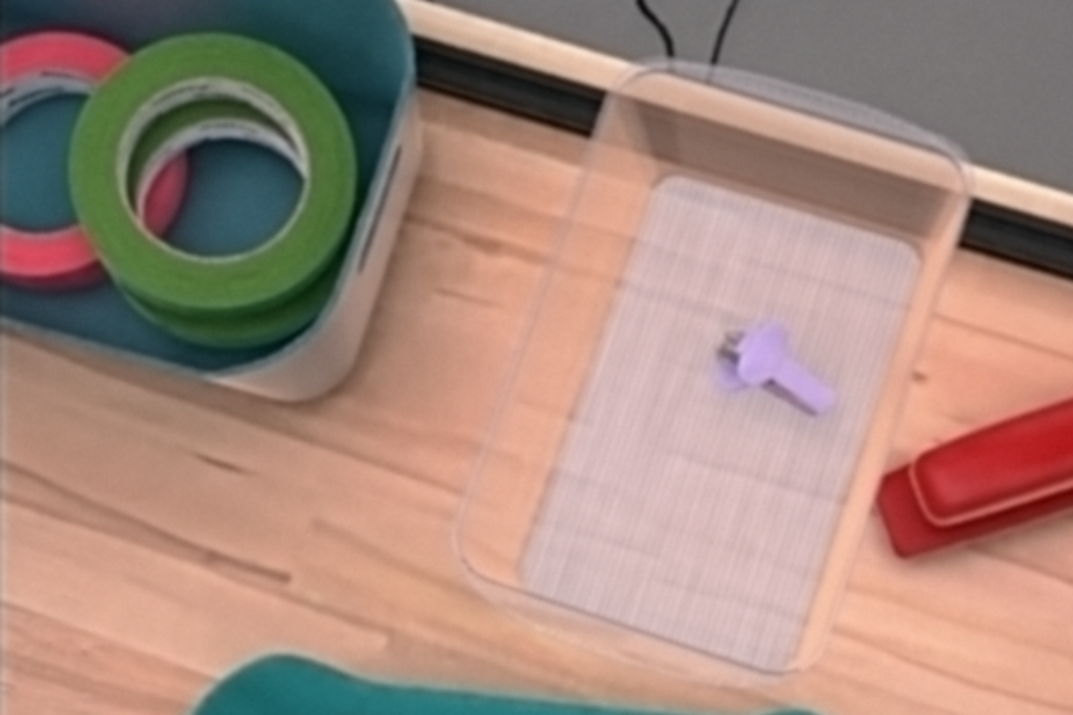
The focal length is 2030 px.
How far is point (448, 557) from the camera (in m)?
0.91
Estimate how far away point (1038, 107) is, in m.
1.83
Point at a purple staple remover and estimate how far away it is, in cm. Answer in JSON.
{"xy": [777, 369], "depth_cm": 88.3}
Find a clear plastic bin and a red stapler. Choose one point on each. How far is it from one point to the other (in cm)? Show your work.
Clear plastic bin: at (679, 500), depth ≈ 90.7 cm
Red stapler: at (1004, 458), depth ≈ 84.0 cm
Gap across the image ≈ 13.4 cm
Depth gap = 90.7 − 84.0 = 6.7 cm
Distance = √(gap across the image² + depth gap²) = √(13.4² + 6.7²) = 15.0 cm
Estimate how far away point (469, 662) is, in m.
0.90
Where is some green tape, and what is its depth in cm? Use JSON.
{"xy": [242, 123], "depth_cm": 92.0}
